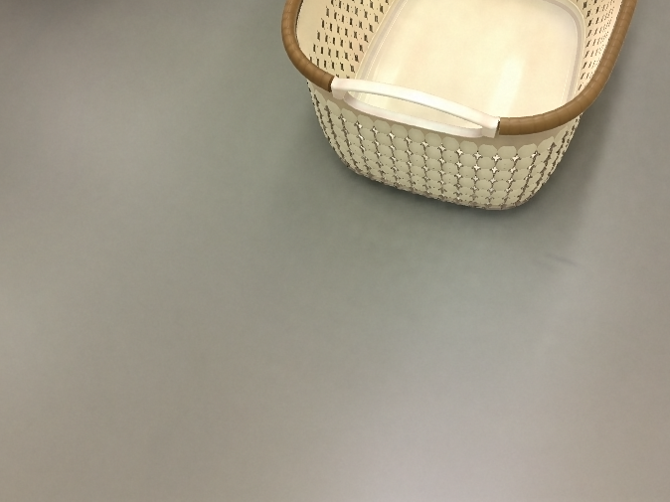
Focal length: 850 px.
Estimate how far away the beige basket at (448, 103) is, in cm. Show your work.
Actual size ≈ 20.8 cm
Edge pixels: (297, 69), (613, 69)
Size in pixels = 613 − 297 = 316 px
Distance = focal length × actual size ÷ size in pixels = 850 × 20.8 ÷ 316 = 55.9 cm
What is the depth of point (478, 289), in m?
0.654
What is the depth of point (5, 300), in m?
0.675
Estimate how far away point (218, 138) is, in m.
0.742
